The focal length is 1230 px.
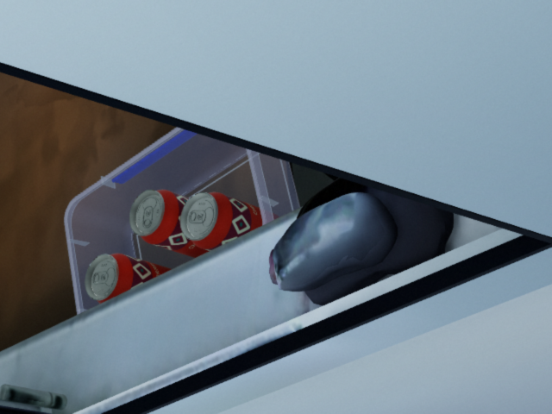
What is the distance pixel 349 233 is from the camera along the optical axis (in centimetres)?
106.7

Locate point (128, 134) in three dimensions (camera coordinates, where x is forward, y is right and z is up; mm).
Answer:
(1657, -197, 97)

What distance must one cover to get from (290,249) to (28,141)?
31.50 inches

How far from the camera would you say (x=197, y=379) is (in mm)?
1148

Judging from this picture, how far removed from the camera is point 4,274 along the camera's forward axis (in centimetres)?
175.8

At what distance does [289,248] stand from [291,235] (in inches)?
0.49

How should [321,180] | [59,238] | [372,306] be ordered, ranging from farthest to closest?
[321,180], [59,238], [372,306]

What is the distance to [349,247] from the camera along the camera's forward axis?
1067mm

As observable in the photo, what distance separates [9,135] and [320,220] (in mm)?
872

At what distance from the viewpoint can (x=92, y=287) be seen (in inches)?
56.77

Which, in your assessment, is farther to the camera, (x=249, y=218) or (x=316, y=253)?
(x=249, y=218)

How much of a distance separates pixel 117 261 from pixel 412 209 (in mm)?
478

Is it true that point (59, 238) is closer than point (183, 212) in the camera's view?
No

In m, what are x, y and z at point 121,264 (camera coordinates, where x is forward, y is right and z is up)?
(1.425, -0.179, -0.066)

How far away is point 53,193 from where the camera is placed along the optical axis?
5.680 feet

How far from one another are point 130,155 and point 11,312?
0.289m

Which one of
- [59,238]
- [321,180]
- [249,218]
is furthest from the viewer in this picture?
[321,180]

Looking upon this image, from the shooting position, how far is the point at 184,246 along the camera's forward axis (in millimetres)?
1428

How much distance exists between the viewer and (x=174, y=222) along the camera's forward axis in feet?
4.588

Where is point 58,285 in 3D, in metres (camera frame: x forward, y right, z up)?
(1.674, -0.295, -0.106)

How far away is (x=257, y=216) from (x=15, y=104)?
61.4cm

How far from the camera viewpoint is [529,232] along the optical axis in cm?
91.2

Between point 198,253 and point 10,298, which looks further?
point 10,298
